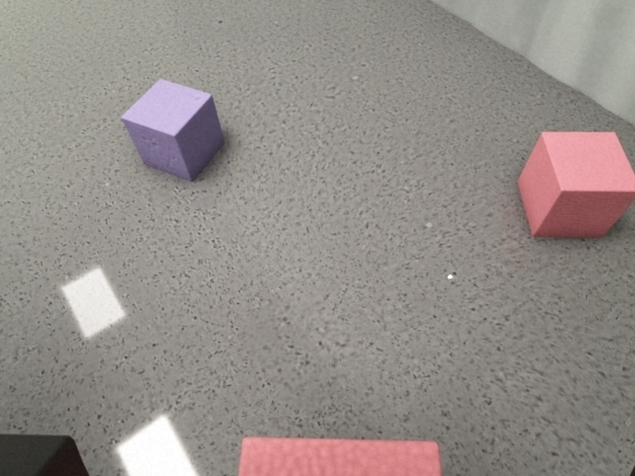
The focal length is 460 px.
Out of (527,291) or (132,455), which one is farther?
(527,291)

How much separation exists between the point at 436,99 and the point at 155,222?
0.280m

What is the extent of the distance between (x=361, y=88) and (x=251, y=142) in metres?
0.125

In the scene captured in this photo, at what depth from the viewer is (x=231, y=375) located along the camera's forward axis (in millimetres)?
293

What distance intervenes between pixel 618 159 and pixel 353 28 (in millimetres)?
312

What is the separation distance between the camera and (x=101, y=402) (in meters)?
0.286

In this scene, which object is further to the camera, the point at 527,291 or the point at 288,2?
the point at 288,2

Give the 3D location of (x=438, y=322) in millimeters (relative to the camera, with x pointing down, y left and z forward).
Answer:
(57, -82, 309)

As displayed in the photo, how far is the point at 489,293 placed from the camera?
0.320 m

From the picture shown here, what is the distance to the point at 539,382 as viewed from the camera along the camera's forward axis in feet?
0.934

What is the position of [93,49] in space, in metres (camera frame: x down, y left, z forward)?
(-0.205, 0.244, 0.499)

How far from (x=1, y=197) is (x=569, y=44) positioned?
0.517m

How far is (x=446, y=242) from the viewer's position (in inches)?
13.58

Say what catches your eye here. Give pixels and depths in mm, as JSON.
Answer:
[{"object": "red block", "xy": [571, 168], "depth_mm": 310}, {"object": "purple block", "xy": [159, 117], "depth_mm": 354}]

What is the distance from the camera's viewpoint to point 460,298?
31.8 cm

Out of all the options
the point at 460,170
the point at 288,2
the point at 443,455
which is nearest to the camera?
the point at 443,455

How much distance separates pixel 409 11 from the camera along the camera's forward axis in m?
0.524

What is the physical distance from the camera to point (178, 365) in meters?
0.297
